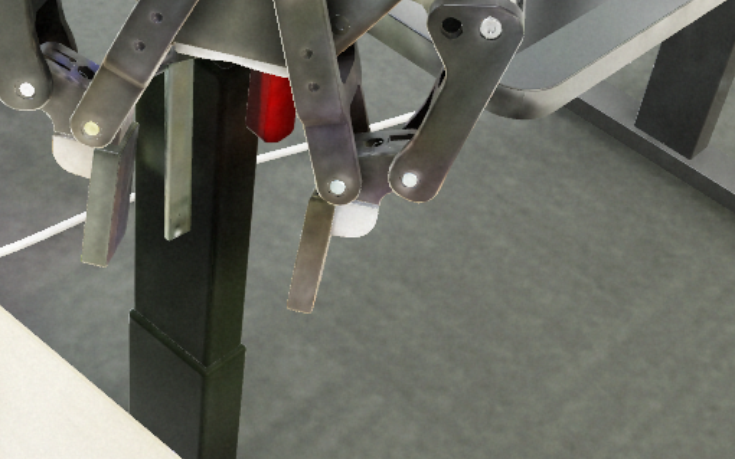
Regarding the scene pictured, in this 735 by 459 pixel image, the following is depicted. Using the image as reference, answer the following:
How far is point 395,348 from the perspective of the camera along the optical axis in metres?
1.43

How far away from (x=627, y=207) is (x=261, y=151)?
447mm

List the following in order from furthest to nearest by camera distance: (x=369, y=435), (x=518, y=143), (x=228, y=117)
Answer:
(x=518, y=143), (x=369, y=435), (x=228, y=117)

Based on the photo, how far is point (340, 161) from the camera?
1.169ft

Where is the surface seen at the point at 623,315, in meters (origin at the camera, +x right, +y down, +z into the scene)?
(0.286, 0.097, 1.503)

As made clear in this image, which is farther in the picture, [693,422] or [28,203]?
[28,203]

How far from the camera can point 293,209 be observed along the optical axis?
1563 millimetres

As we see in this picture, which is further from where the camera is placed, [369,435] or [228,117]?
[369,435]

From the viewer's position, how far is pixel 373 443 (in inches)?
52.49

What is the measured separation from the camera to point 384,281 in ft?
4.91

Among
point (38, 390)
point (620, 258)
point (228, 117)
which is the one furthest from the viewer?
point (620, 258)

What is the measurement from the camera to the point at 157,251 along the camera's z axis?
37.92 inches

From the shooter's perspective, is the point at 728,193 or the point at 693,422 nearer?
the point at 693,422

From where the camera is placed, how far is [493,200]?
5.304ft

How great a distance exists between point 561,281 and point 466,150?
236mm

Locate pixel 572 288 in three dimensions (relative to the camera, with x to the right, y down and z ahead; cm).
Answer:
(23.2, 6.7, 152.5)

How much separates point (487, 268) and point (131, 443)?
1121 millimetres

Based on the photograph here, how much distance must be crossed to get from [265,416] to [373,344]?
0.15 meters

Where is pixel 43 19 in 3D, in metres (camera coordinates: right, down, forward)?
(-0.087, -0.057, 0.372)

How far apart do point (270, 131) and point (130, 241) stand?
76.2 centimetres

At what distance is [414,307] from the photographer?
1.47 meters

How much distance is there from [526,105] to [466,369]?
0.88 meters

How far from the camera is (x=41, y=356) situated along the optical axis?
0.45 m
